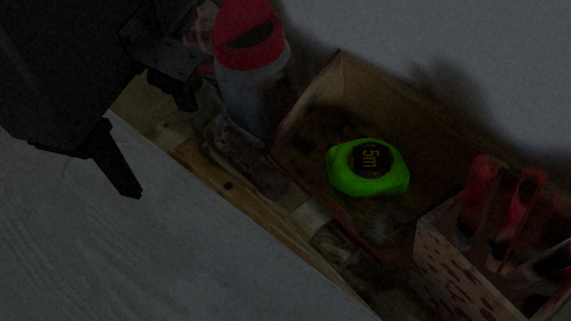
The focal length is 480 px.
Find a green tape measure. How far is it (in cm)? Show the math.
Location: (377, 162)
Edges: (326, 184), (405, 163)
Apparent span = sqrt((405 - 326)^2 + (184 - 163)^2) = 82 px
Actual span ≈ 6.9 cm
Depth = focal length * actual span / apparent span = 480 * 6.9 / 82 = 40.4 cm
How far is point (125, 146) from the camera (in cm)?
41.8
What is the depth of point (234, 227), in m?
0.35
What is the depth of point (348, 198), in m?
0.41
